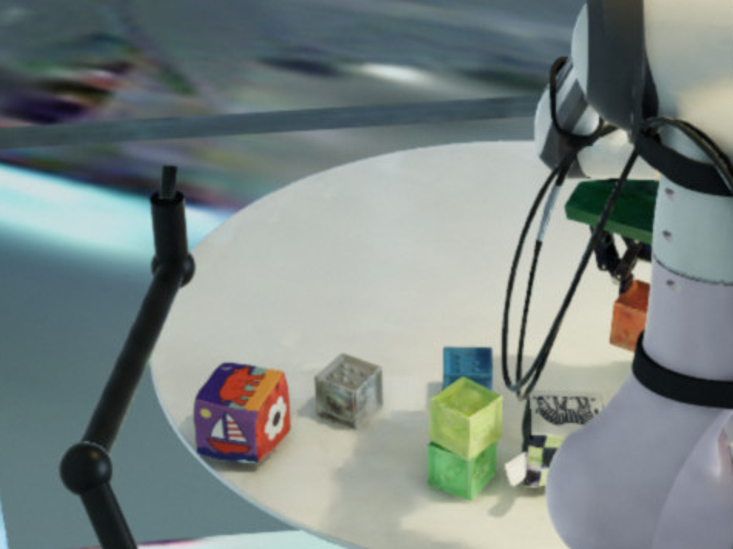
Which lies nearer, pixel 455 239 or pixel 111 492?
pixel 111 492

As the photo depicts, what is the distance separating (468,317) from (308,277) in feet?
0.719

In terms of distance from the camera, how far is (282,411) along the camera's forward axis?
6.297 feet

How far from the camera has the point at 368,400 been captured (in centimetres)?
196.5

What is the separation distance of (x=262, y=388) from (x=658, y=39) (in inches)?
31.12

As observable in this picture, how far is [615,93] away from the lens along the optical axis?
1240mm

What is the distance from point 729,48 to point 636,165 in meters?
0.423

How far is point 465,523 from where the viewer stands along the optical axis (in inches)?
71.87

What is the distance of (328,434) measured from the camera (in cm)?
195.7

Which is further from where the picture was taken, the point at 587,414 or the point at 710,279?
the point at 587,414

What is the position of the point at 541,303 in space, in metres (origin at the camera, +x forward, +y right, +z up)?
(2.171, 0.214, -0.036)

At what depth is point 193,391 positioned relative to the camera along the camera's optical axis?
202.9 cm

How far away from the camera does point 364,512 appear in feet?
6.046

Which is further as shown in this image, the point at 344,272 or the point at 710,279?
the point at 344,272

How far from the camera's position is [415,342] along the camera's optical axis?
2105mm

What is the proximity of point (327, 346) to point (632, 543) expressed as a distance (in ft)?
2.808

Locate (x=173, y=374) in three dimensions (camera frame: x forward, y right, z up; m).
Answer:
(2.058, -0.225, -0.116)

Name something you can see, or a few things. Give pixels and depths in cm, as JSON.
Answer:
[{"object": "grey building block", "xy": [345, 377], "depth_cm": 195.6}, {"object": "multicoloured toy cube", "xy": [244, 403], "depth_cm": 187.2}, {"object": "green building block", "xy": [461, 479], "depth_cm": 185.2}, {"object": "yellow-green building block", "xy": [467, 417], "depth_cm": 179.7}]
